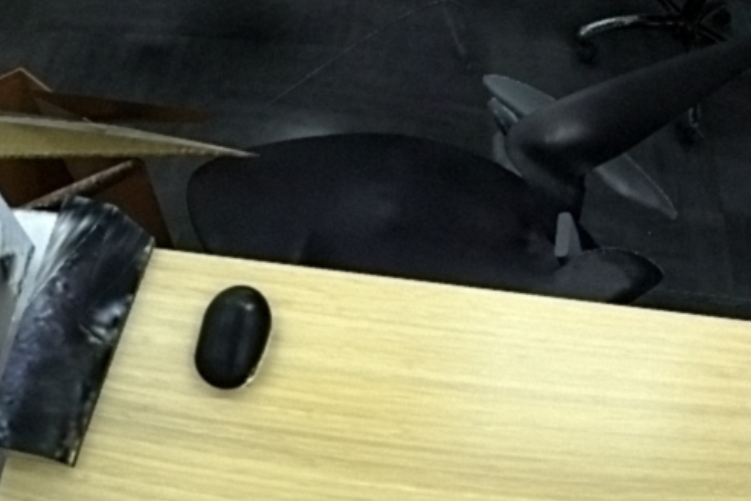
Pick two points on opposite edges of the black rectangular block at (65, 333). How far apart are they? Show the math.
Real size ≈ 8.7 cm
Opposite edges: (21, 317), (114, 351)
Size in pixels = √((114 - 21)² + (351 - 317)²) = 99 px
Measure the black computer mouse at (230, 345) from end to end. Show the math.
Real size ≈ 9.3 cm
Opposite edges: (218, 389), (248, 285)
Size in pixels = √((248 - 218)² + (389 - 285)²) = 108 px
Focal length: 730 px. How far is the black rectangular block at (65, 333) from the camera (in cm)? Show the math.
Distance from the camera = focal length × real size / size in pixels = 730 × 8.7 / 99 = 64.2 cm
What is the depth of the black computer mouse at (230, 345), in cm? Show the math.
Distance from the camera = focal length × real size / size in pixels = 730 × 9.3 / 108 = 62.9 cm
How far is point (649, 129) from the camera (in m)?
0.73
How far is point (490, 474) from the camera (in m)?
0.56
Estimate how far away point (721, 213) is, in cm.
156.9
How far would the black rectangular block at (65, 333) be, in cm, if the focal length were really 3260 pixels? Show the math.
Distance from the camera = focal length × real size / size in pixels = 3260 × 8.7 / 99 = 286.5 cm
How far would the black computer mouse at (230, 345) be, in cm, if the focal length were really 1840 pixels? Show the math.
Distance from the camera = focal length × real size / size in pixels = 1840 × 9.3 / 108 = 158.4 cm
